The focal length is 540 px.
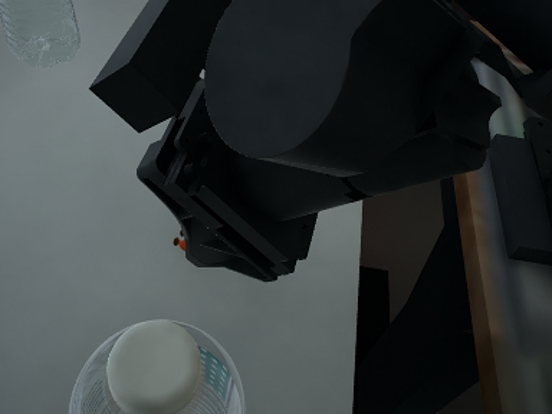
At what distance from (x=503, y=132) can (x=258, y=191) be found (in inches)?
17.22

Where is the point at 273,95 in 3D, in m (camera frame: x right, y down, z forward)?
(-0.001, -0.033, 0.158)

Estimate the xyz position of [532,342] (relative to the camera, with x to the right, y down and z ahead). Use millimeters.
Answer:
(213, 113, 446)

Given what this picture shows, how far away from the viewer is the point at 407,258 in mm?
1402

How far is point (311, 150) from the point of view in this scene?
157 millimetres

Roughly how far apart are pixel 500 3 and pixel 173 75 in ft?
0.39

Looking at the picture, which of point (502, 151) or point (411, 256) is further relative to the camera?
point (411, 256)

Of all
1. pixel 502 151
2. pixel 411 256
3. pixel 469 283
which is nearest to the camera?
pixel 469 283

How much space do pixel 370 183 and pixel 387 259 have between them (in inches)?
47.19

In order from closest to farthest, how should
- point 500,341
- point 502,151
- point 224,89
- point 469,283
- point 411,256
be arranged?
1. point 224,89
2. point 500,341
3. point 469,283
4. point 502,151
5. point 411,256

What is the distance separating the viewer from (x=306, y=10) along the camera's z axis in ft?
0.50

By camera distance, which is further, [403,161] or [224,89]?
[403,161]

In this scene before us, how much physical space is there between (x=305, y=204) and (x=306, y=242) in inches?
2.15

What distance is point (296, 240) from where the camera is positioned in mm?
286

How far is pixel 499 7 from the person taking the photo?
190mm

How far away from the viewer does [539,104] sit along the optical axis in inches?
7.17

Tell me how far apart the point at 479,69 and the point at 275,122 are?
0.58 metres

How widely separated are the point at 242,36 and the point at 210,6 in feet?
0.21

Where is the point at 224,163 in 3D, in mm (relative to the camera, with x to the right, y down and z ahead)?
(-24, -21, 256)

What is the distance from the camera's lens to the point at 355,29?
0.464 ft

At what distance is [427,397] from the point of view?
76.3cm

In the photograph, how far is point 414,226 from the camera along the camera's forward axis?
1468 mm

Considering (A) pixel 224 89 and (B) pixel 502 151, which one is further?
(B) pixel 502 151
